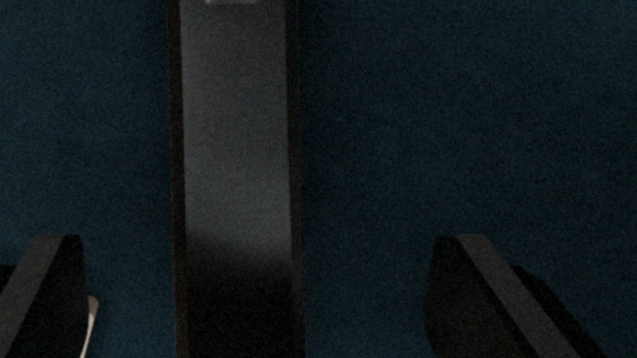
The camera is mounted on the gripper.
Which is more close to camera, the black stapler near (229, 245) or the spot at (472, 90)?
Going with the black stapler near (229, 245).
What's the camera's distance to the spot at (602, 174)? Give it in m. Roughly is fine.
It's roughly 0.18 metres from the lens.
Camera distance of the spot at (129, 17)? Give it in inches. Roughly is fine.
About 5 inches.
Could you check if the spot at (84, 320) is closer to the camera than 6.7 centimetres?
No.
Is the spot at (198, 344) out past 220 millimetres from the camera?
No.
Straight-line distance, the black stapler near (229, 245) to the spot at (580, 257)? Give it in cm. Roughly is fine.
Approximately 13 centimetres.
